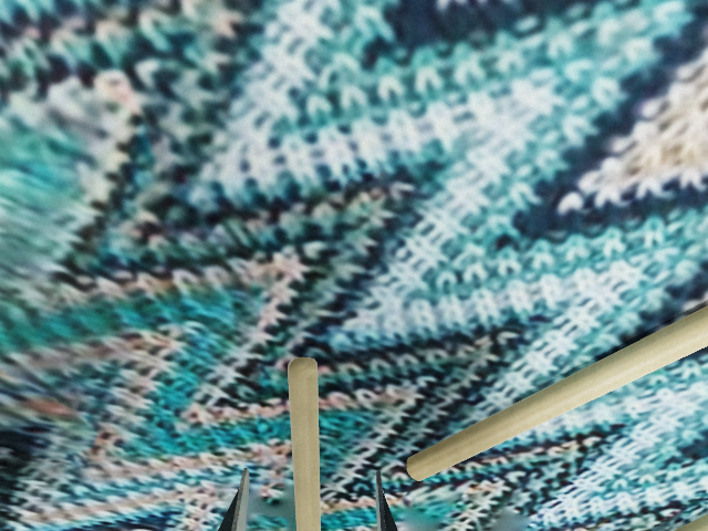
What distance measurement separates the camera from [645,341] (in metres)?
0.130

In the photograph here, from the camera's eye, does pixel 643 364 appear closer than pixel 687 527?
Yes

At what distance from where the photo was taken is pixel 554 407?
0.136m

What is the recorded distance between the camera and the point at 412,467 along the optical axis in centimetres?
15.0

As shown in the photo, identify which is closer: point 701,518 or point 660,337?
point 660,337

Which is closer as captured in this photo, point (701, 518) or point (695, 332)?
point (695, 332)

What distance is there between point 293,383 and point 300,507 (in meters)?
0.045

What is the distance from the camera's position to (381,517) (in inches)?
4.39

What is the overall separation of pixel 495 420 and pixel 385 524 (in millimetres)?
43

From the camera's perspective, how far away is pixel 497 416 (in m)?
0.143

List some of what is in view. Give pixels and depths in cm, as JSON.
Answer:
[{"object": "chopstick", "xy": [303, 417], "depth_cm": 13.6}]

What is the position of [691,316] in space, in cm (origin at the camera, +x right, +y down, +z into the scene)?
(6.7, 1.0, 12.7)

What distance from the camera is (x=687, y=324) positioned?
0.126m

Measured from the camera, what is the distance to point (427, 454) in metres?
0.149

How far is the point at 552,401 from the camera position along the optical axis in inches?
5.36

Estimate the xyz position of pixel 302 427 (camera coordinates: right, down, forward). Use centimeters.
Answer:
(-1.1, 3.5, 13.8)

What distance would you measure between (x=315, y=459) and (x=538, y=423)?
50mm
